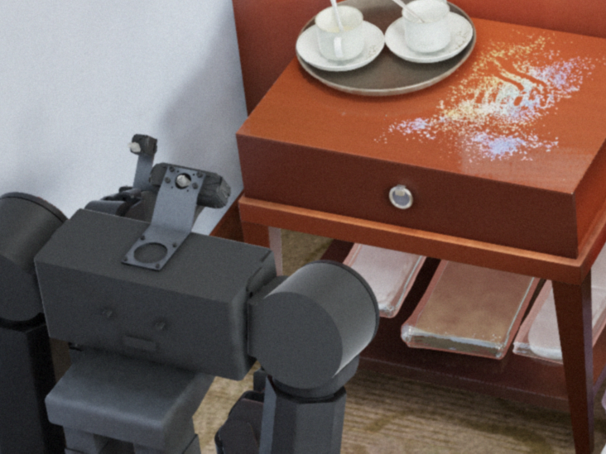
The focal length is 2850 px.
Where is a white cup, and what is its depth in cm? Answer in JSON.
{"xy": [328, 35], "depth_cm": 428.9}
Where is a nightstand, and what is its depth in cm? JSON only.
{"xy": [263, 165], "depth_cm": 423.0}
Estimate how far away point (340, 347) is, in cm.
322.1
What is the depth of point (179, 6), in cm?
443.1
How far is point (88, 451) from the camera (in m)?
3.345
